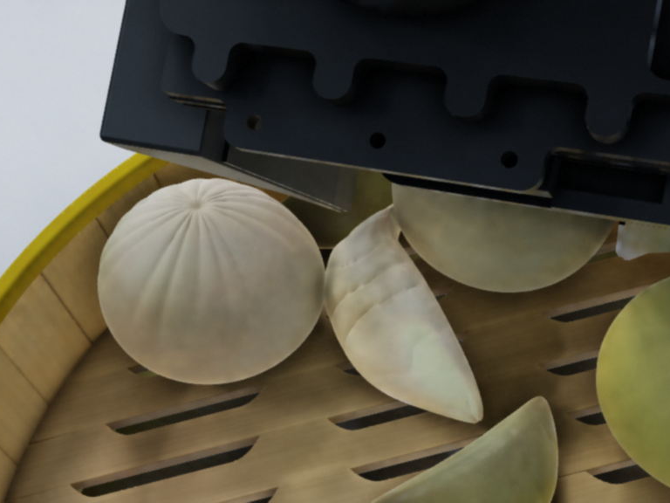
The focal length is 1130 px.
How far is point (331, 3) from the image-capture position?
16.7cm

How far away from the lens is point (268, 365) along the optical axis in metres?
0.255

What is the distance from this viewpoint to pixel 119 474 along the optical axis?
0.265m

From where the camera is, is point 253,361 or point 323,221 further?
point 323,221

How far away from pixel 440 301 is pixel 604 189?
0.347 ft

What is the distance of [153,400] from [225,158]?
9.0 cm

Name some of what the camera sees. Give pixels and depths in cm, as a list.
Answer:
- off-white pleated dome (210, 268): 24.3 cm

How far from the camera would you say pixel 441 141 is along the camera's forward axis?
16.6cm

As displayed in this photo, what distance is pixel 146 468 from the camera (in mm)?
265

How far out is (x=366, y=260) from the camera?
0.248m

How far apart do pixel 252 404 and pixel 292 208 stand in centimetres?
5.1

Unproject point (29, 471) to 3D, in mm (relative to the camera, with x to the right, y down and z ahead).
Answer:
(-72, 52, 269)

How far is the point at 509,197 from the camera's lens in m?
0.176

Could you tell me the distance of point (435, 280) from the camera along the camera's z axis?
27.8 cm

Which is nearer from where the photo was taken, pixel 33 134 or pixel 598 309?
pixel 598 309

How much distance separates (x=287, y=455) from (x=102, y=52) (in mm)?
186

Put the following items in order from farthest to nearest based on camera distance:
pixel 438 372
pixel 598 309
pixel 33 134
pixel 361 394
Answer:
pixel 33 134, pixel 598 309, pixel 361 394, pixel 438 372

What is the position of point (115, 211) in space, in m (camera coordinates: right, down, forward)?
(-0.052, -0.009, 0.270)
